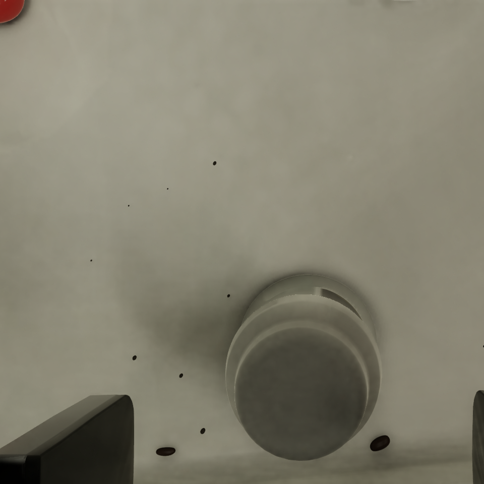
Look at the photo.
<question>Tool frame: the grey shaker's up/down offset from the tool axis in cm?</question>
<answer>up 0.3</answer>
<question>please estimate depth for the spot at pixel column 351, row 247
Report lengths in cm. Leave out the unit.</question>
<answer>19.8</answer>
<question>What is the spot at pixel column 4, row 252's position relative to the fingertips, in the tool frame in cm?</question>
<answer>left 9.9, then up 3.3, then forward 8.0</answer>
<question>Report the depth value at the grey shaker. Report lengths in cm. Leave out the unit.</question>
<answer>12.6</answer>
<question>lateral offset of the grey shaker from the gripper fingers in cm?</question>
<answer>left 0.3</answer>
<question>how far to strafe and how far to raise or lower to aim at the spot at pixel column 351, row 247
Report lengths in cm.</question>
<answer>right 1.4, then up 3.4</answer>
